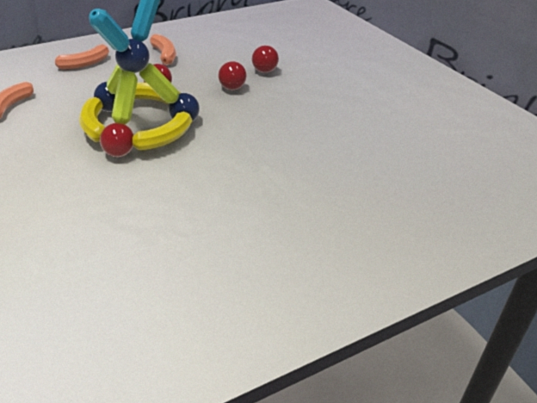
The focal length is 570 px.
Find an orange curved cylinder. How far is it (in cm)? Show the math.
Location: (70, 63)
Endpoints: (55, 65), (109, 51)
Apparent size = √((109 − 55)² + (65 − 51)²) = 56 px
True size ≈ 7.5 cm
Depth = focal length × true size / apparent size = 570 × 7.5 / 56 = 76.3 cm
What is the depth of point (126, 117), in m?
0.579
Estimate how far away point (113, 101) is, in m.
0.644
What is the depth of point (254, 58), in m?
0.732
